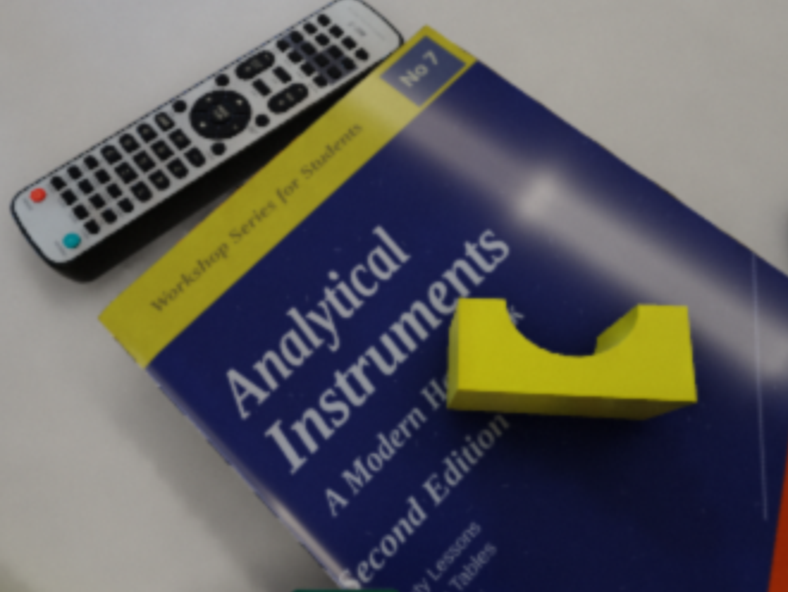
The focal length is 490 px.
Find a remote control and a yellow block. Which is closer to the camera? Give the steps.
Remote control: at (213, 146), depth ≈ 23.0 cm
Yellow block: at (481, 347), depth ≈ 13.6 cm
Comparison: 13.6 < 23.0
Answer: yellow block
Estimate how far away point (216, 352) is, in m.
0.17
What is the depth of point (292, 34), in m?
0.25
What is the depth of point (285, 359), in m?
0.17
